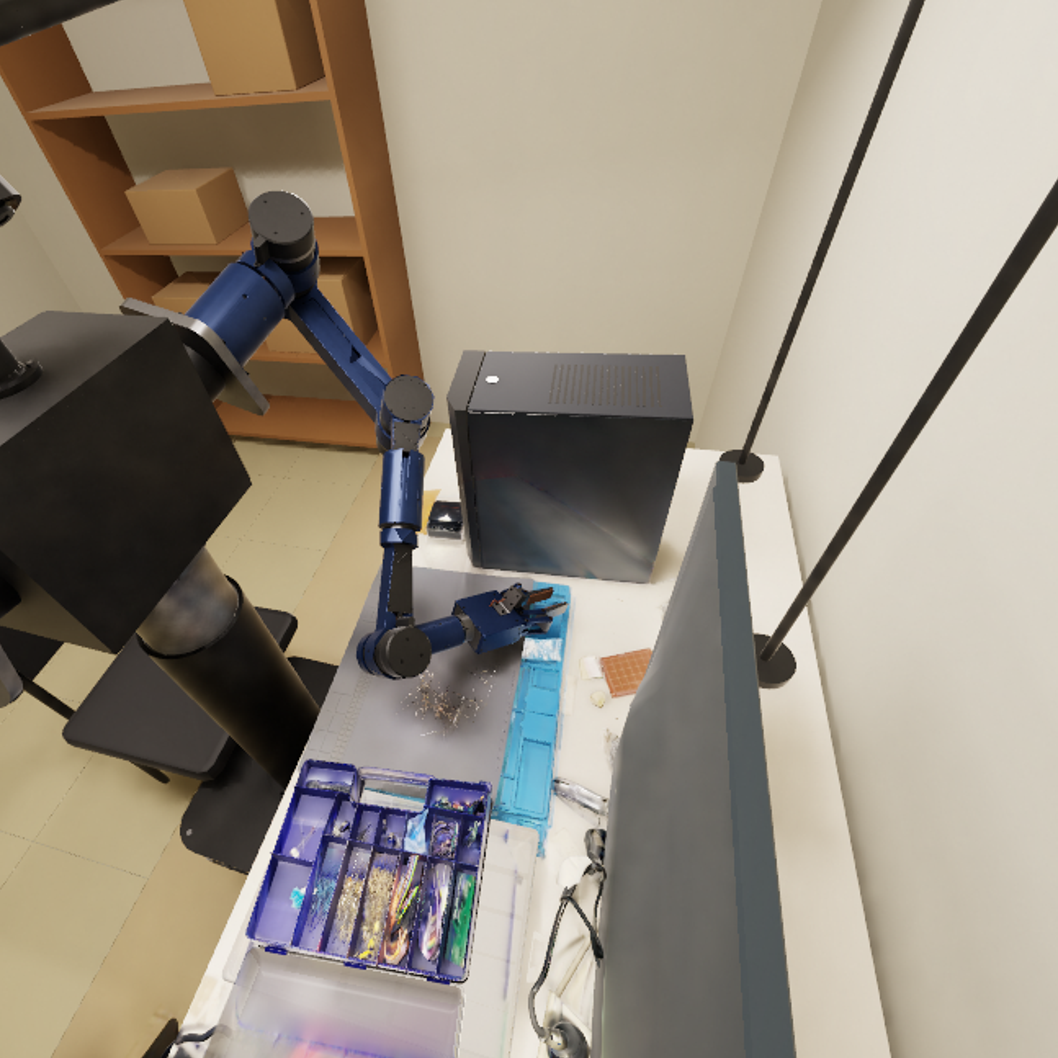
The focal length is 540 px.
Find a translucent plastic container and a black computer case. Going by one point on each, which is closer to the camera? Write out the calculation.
Translucent plastic container: pixel (298, 1032), depth: about 57.1 cm
Black computer case: pixel (587, 455), depth: about 79.5 cm
Depths: 57.1 < 79.5
Closer: translucent plastic container
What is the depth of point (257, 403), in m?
0.746
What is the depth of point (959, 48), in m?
0.738
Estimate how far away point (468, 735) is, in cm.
82.4
